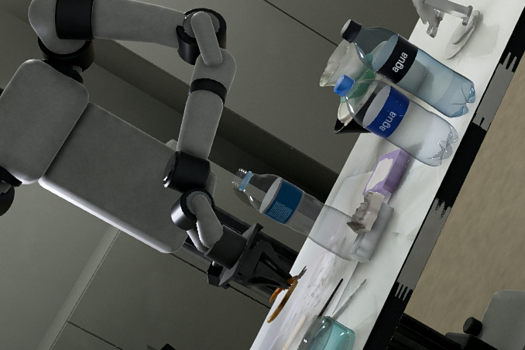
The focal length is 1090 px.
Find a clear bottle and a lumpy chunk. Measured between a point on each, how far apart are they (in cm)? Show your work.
Clear bottle: pixel (423, 138), depth ≈ 155.7 cm
Lumpy chunk: pixel (369, 204), depth ≈ 165.2 cm
Difference in the image plane ≈ 13.2 cm
Depth difference = 165.2 − 155.7 = 9.5 cm
Straight-line distance = √(difference in the image plane² + depth difference²) = √(13.2² + 9.5²) = 16.3 cm
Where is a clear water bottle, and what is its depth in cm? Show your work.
Pixel: (333, 221)
Edges: (234, 174), (353, 241)
Size in the image = √((353 − 234)² + (241 − 174)²) = 137 px
Actual size ≈ 20.9 cm
Depth = focal length × actual size / size in the image = 1090 × 20.9 / 137 = 166.3 cm
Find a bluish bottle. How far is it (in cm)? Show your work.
Pixel: (424, 85)
Edges: (357, 35), (466, 103)
Size in the image = √((466 − 357)² + (103 − 35)²) = 128 px
Actual size ≈ 18.9 cm
Depth = focal length × actual size / size in the image = 1090 × 18.9 / 128 = 160.9 cm
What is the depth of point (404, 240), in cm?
155.5
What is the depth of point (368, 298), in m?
1.554
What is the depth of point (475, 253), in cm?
325.5
